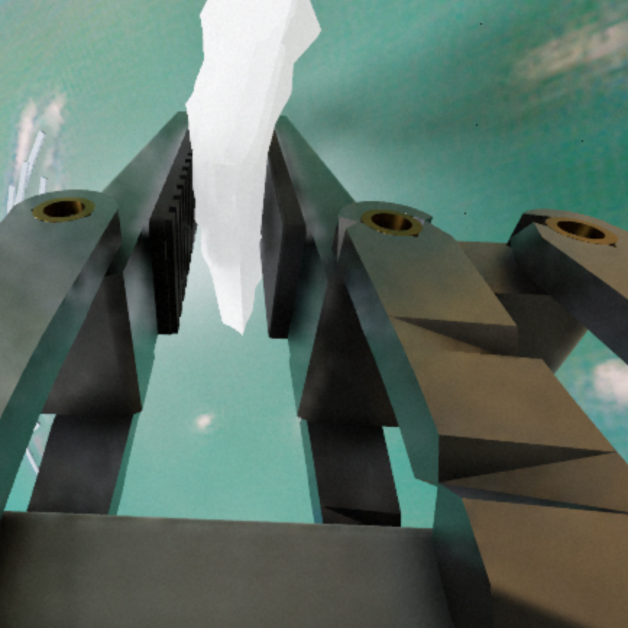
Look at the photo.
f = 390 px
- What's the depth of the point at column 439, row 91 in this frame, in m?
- Close to 0.135 meters.
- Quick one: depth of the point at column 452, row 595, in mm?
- It's roughly 20 millimeters from the lens.
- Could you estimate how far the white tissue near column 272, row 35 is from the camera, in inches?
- Roughly 2.0 inches.
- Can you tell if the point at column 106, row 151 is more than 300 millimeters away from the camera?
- no
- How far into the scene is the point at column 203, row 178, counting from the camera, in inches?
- 2.5 inches from the camera.
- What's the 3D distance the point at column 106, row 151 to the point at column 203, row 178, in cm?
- The distance is about 12.5 centimeters.
